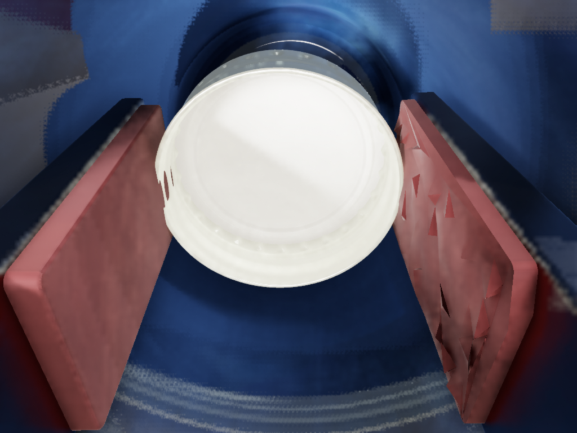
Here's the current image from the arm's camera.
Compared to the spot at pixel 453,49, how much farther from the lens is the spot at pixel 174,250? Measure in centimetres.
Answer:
~3.7 centimetres
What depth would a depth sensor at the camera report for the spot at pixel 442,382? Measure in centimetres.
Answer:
~7.3 centimetres
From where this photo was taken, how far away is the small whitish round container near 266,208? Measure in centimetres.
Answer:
~8.7 centimetres
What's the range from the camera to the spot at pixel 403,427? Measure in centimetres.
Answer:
~7.1 centimetres
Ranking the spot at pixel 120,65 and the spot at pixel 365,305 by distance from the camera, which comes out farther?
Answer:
the spot at pixel 365,305
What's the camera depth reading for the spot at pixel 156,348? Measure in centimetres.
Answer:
~8.1 centimetres
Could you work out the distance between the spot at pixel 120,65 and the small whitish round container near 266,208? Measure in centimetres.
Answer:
~3.5 centimetres
